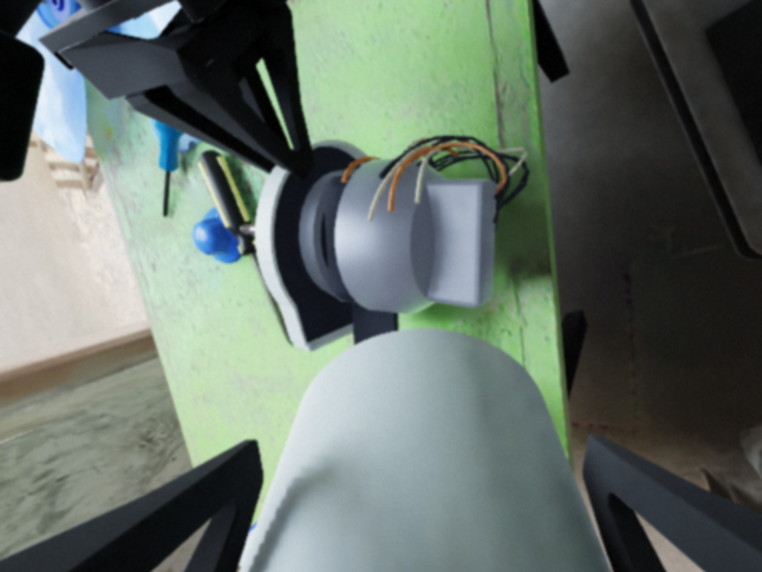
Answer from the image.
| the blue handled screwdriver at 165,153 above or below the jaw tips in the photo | above |
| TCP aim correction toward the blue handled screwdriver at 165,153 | 0.24 m left; 0.08 m up |
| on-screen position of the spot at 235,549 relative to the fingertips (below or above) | below |
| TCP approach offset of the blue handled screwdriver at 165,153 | 0.32 m |
